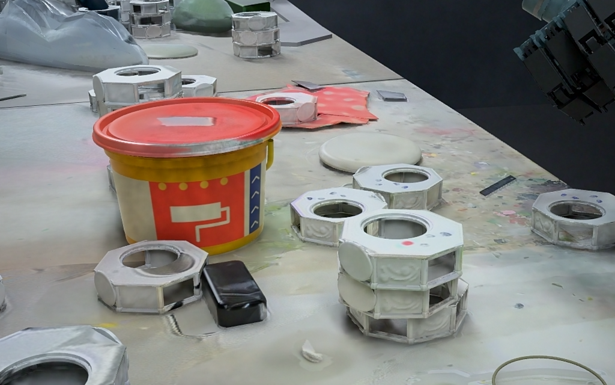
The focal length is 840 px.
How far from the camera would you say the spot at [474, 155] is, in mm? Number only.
1380

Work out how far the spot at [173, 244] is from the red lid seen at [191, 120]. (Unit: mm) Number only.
157

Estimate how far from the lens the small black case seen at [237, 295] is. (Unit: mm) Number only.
873

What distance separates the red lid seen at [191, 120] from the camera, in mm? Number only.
1032

